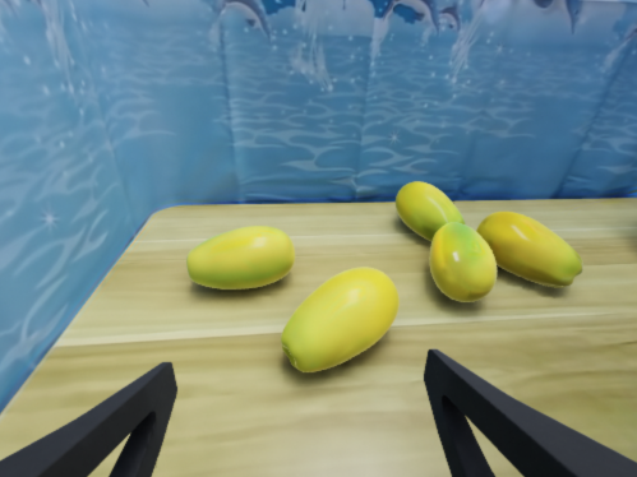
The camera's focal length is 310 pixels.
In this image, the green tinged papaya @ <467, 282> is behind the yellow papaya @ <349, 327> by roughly 0.06 meters.
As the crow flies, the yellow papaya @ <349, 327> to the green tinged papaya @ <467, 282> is 0.14 meters.
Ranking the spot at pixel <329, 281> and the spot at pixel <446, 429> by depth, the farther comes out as the spot at pixel <329, 281>.
